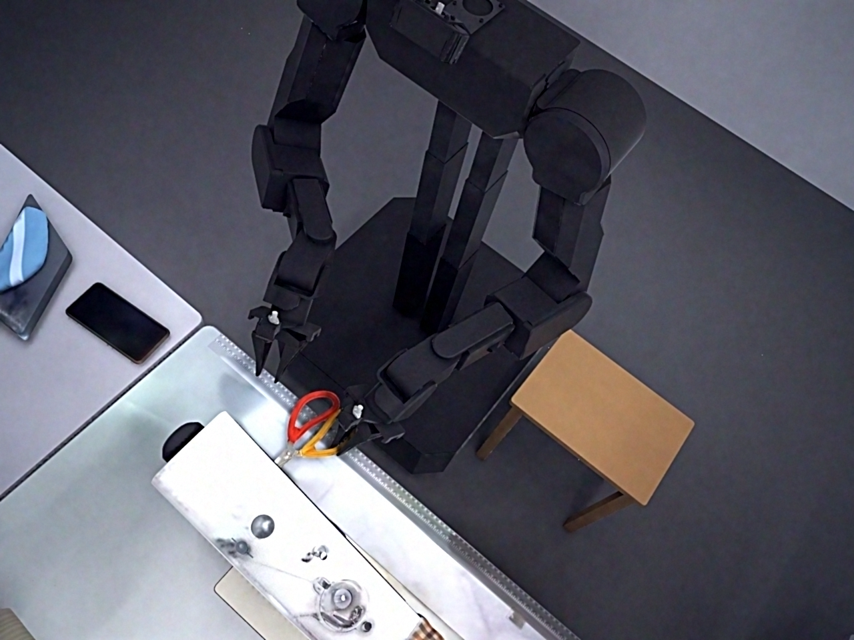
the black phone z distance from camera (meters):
1.091
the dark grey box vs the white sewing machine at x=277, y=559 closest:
white sewing machine
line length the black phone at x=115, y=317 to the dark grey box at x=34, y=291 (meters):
0.133
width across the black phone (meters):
0.078
